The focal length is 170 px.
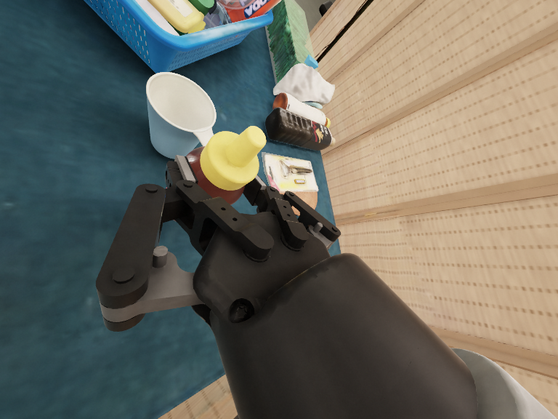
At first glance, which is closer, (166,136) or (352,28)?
(166,136)

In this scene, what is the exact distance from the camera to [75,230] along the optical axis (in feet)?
0.686

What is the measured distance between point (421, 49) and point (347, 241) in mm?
1038

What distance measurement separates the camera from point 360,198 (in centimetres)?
99.6

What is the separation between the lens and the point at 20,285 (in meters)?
0.178

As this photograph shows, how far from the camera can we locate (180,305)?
6.5cm

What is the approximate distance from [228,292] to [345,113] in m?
1.348

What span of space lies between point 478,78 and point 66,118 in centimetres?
126.2

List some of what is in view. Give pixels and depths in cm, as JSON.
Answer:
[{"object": "blue basket", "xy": [163, 58], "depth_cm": 27.0}, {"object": "light blue cup", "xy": [181, 102], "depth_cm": 25.9}, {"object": "white plastic package", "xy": [304, 76], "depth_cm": 47.5}, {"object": "dark bottle", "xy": [306, 132], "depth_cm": 46.4}, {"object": "razor", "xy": [275, 172], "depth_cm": 43.8}]

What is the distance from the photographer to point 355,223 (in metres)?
0.990

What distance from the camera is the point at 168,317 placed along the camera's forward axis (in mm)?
249

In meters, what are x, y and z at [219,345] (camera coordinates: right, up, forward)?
(-0.022, -0.049, 0.061)

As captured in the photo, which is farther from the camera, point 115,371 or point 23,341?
point 115,371

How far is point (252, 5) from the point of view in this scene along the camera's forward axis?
1.147ft

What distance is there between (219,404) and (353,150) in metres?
1.383

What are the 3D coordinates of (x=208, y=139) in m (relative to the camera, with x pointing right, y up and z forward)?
(-0.097, 0.096, 0.234)

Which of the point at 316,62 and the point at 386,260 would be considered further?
the point at 386,260

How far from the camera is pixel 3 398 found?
160 mm
